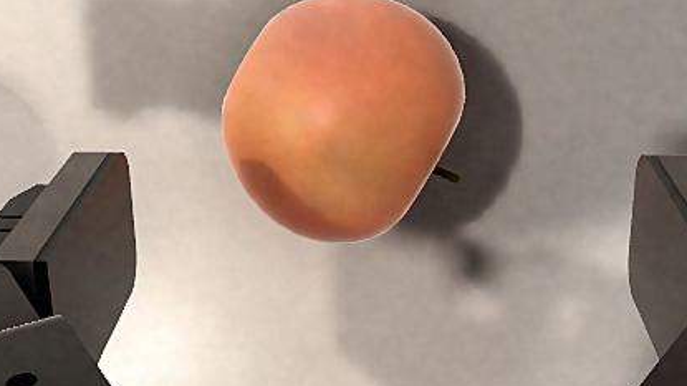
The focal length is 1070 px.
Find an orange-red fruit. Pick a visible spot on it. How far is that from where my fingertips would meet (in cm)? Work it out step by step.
Where the fingertips would meet: pixel (380, 210), depth ≈ 15.8 cm
Orange-red fruit: pixel (340, 138), depth ≈ 18.0 cm
Ahead = object depth - fingertip depth = 18.0 - 15.8 = 2.2 cm
Right of the fingertips ≈ -0.6 cm
Down from the fingertips ≈ -1.0 cm
Distance = √(ahead² + right² + down²) = √(2.2² + (-0.6)² + (-1.0)²) = 2.5 cm
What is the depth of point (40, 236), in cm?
12.6
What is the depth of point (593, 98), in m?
0.23
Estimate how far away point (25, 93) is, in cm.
22.9
